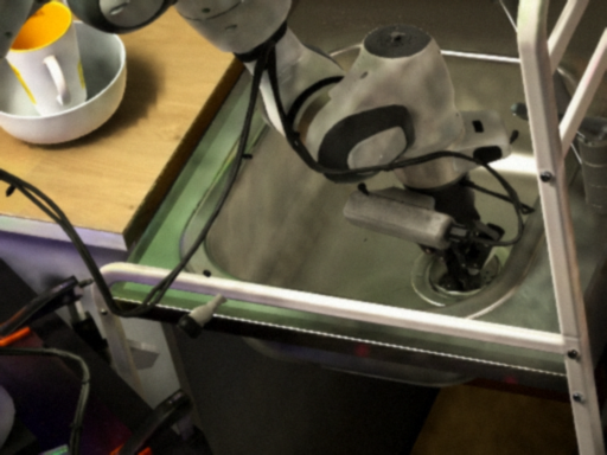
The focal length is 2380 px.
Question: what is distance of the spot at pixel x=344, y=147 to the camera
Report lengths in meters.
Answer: 2.47

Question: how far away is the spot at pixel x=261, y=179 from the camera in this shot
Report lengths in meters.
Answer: 2.73

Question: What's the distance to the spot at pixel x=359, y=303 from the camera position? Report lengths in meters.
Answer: 2.40

